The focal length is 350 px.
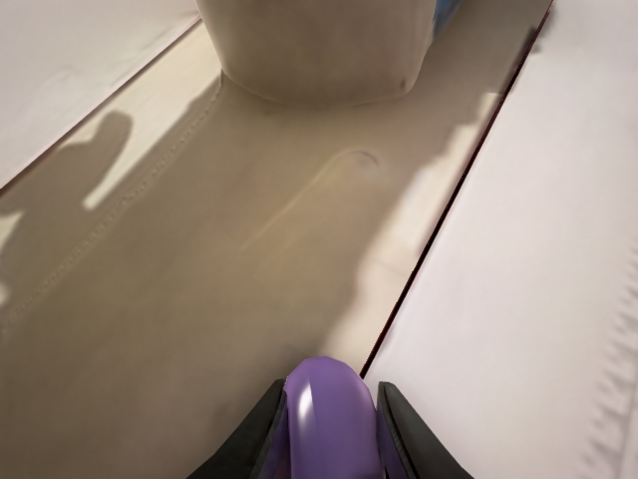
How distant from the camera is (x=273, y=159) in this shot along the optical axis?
15.7 cm

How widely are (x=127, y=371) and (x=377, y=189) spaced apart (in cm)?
11.2

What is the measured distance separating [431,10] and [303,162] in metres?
0.09

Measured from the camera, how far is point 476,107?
0.524 feet

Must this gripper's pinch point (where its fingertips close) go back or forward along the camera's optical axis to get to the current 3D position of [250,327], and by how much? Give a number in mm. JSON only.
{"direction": "forward", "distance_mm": 28}

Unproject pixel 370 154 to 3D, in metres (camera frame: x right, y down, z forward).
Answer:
(0.022, -0.037, 0.153)

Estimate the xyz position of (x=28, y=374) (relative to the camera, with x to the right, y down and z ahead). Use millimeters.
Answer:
(-100, 46, 121)

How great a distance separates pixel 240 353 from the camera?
11.7 centimetres

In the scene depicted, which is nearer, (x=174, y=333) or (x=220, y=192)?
(x=174, y=333)

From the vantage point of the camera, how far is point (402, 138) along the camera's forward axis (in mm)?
155

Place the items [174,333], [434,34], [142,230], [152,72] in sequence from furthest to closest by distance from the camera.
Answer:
[152,72]
[434,34]
[142,230]
[174,333]

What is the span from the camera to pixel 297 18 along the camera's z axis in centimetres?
13.7

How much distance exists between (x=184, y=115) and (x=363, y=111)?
8.9 cm

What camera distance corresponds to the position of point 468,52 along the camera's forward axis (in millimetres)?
178

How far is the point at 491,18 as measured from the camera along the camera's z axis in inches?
7.47

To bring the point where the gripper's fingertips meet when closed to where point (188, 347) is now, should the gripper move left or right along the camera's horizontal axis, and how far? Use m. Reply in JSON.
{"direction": "left", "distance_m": 0.047}

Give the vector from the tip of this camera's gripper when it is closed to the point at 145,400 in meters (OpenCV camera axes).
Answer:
(-0.059, 0.009, 0.020)

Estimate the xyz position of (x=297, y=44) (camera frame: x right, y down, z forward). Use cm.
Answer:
(-0.9, -8.0, 14.5)

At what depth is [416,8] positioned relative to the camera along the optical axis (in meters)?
0.14

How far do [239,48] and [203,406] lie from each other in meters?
0.15

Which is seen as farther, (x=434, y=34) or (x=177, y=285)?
(x=434, y=34)

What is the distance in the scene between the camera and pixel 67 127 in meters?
0.18

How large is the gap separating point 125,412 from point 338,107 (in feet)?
0.49

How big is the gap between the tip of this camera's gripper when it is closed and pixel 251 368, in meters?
0.03

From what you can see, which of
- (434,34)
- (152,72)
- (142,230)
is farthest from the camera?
(152,72)

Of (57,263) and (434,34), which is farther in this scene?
(434,34)

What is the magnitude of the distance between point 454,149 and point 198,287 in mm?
118
